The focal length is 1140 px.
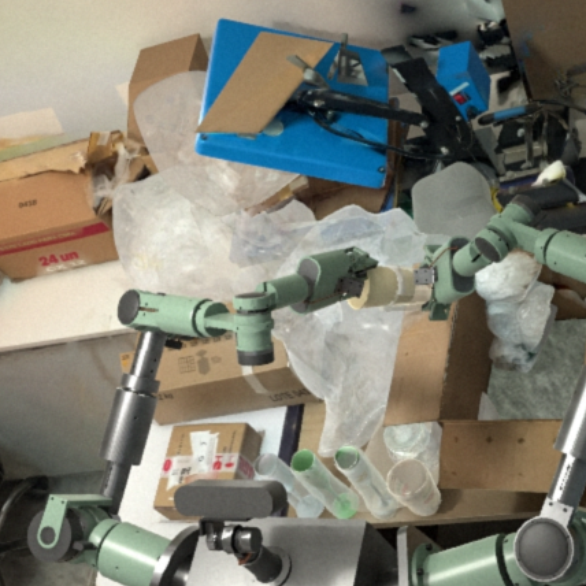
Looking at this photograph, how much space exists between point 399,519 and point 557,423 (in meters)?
0.467

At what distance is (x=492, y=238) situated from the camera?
1.721 m

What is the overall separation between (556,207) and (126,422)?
1.036 metres

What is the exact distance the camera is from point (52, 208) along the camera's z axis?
2.998m

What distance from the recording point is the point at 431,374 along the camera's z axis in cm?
216.8

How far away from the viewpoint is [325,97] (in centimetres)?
244.8

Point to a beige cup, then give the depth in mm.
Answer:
[378,288], 1971 mm

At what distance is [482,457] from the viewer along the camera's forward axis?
203.4 centimetres

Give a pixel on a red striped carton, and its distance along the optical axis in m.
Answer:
[33,200], 3.029 m

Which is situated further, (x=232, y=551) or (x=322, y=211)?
(x=322, y=211)

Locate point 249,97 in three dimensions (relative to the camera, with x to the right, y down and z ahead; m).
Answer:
(-0.090, -0.412, 2.423)

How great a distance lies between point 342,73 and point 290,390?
0.703 m

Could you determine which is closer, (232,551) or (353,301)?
(232,551)

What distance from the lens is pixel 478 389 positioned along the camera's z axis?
7.560 feet

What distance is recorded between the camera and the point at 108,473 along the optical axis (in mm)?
1957

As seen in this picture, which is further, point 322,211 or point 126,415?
point 322,211

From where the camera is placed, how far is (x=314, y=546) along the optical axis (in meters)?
1.633

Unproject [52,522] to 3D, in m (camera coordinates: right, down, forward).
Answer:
(-0.380, 0.364, 1.840)

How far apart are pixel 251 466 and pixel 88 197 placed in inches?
34.11
